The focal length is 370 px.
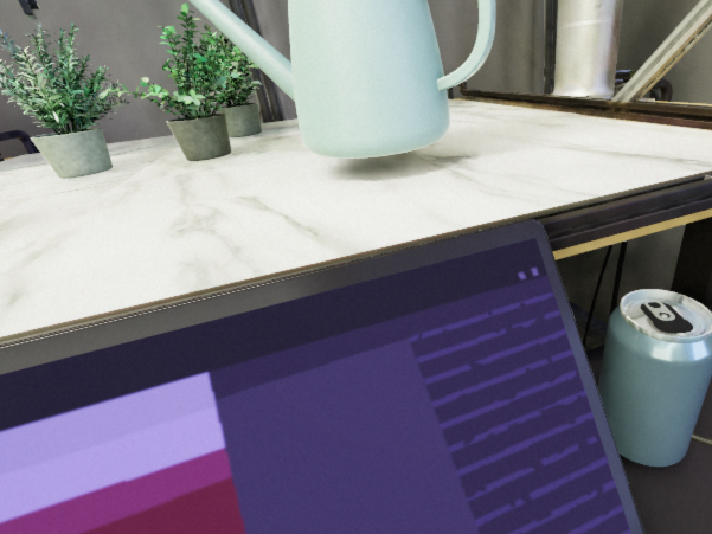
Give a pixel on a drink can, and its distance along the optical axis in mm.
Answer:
(648, 346), 206 mm

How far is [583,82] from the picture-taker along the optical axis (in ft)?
1.702

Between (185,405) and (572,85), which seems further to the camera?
(572,85)

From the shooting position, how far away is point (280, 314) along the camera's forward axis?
17.3cm

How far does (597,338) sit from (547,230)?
1.149 m

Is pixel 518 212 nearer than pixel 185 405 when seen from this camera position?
No

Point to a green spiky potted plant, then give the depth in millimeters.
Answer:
(68,147), 508 millimeters

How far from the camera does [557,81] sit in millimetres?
557

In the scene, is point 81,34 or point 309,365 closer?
point 309,365

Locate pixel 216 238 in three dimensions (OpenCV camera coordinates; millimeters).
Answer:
(-82, -20, 256)

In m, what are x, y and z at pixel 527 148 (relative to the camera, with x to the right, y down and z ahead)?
(0.177, -0.121, 0.340)

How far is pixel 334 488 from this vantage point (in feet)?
0.537

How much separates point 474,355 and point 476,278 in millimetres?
37

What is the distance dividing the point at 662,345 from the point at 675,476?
0.388 feet

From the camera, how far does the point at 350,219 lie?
0.807ft

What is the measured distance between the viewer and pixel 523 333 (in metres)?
0.173

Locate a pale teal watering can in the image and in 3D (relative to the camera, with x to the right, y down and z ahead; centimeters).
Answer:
(353, 102), at (0.3, -12.5, 27.6)

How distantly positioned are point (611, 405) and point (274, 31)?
3.072ft

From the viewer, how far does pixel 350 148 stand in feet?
0.966

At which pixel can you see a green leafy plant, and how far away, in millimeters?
[207, 142], 510 millimeters

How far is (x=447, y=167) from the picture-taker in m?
0.322
